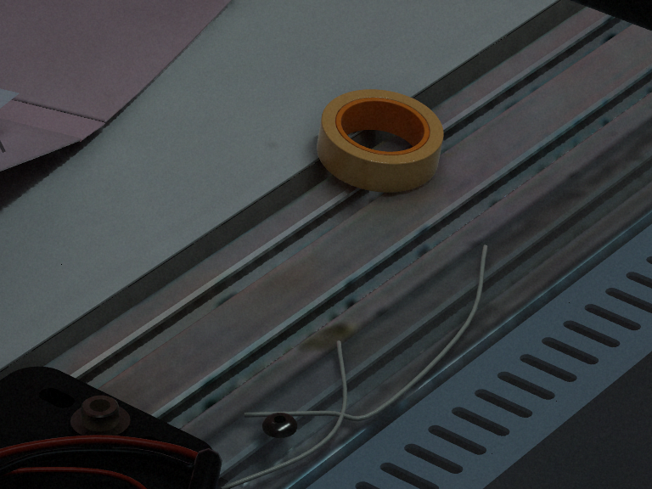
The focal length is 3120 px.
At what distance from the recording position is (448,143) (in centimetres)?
100.3

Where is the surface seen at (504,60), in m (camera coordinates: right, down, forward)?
(0.059, -0.061, 1.033)

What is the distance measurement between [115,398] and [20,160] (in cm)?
11.3

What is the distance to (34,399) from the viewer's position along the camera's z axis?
0.85 m

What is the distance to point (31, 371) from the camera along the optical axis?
85.7 centimetres

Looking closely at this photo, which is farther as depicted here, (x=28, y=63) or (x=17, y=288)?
(x=28, y=63)

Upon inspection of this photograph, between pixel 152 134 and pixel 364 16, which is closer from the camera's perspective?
pixel 152 134

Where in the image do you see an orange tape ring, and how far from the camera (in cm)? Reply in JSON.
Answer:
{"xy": [362, 174], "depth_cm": 95.7}

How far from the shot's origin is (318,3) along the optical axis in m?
1.05

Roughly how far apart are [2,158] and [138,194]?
4.6 centimetres

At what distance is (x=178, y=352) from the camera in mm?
890

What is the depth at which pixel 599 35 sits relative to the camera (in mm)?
1061

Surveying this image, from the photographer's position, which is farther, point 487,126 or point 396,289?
point 487,126

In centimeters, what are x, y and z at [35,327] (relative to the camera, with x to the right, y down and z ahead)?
(-8.3, 2.4, 89.2)

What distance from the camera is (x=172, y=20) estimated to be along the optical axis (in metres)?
1.04

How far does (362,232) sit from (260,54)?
0.342 ft

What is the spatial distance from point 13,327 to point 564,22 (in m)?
0.26

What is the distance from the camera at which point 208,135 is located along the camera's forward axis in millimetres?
981
